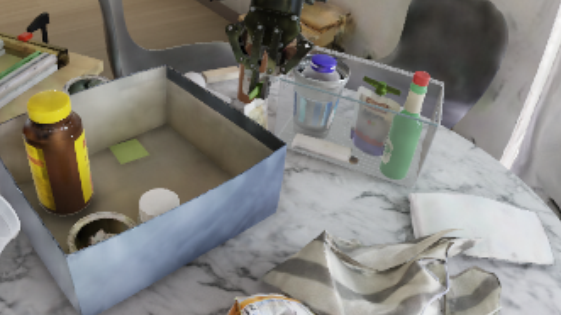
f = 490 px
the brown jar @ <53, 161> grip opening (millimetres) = 78
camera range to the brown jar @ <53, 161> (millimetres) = 579
